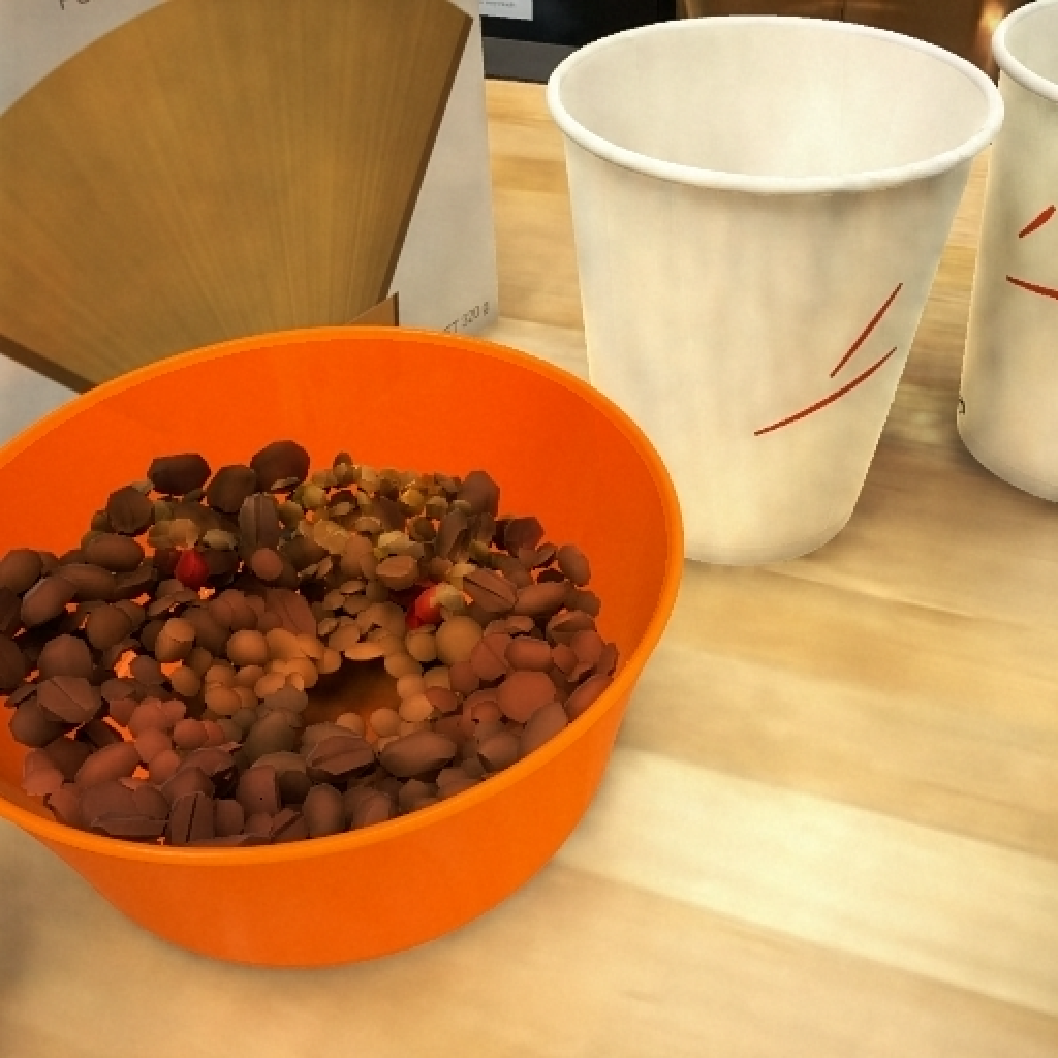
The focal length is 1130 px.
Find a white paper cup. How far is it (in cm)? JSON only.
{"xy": [751, 372], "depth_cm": 19.7}
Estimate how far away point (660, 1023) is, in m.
0.163
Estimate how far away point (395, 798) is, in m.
0.175
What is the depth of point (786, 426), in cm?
20.6
